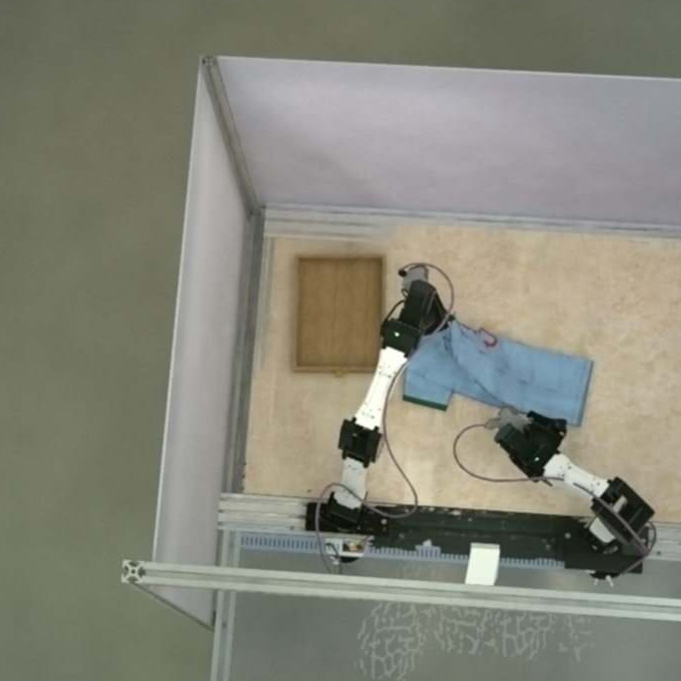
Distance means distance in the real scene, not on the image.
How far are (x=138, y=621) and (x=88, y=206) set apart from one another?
1251 mm

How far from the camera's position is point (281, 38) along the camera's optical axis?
5255mm

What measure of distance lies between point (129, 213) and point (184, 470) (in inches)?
70.44

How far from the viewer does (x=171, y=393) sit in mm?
3269

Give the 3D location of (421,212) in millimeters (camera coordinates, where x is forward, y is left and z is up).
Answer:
(4300, -204, 321)

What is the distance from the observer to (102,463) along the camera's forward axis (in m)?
4.963

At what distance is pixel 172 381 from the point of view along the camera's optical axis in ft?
10.738

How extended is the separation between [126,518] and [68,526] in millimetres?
169

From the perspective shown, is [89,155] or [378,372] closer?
[378,372]

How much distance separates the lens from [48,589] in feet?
16.020

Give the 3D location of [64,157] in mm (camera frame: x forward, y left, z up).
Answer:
(5198, 837, 556)

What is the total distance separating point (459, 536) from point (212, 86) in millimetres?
1271

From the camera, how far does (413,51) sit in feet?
17.131

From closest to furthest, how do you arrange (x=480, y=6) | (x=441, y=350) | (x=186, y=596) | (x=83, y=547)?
(x=186, y=596) < (x=441, y=350) < (x=83, y=547) < (x=480, y=6)

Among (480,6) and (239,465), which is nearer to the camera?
(239,465)

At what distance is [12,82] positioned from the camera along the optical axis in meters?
5.266

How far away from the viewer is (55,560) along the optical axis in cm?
490.2
